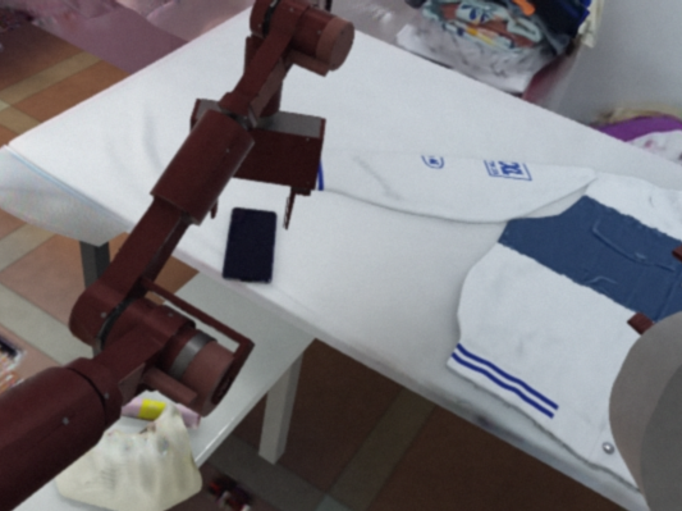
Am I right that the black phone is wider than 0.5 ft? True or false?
False.
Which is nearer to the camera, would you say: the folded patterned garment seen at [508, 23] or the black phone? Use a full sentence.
The folded patterned garment seen at [508, 23] and the black phone differ in depth, and the closer of them is the black phone.
